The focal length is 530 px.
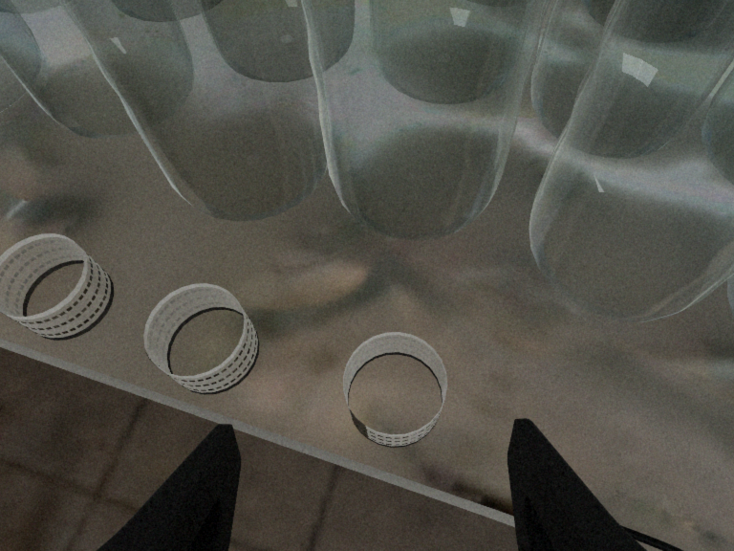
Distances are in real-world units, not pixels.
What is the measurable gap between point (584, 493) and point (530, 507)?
20mm

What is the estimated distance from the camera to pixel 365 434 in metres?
0.170

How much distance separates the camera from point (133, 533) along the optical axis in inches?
3.23

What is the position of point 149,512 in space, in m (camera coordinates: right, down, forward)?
(-0.035, 0.038, 0.087)

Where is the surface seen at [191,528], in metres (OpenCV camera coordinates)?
(-0.030, 0.044, 0.092)

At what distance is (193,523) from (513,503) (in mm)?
64

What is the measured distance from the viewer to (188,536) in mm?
91

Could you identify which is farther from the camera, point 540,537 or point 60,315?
point 60,315

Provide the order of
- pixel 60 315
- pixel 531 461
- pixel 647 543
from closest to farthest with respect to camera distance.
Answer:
pixel 531 461 → pixel 647 543 → pixel 60 315

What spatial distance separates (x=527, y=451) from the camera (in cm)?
10.0

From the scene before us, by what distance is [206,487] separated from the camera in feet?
0.324

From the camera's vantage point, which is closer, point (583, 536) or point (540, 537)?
point (583, 536)

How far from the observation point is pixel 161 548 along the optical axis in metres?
0.082

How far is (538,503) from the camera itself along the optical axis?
93 millimetres

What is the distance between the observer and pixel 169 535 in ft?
0.276

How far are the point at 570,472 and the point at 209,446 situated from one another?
6.8 centimetres

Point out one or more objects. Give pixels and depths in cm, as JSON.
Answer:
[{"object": "white ring", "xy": [372, 345], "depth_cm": 17.4}]
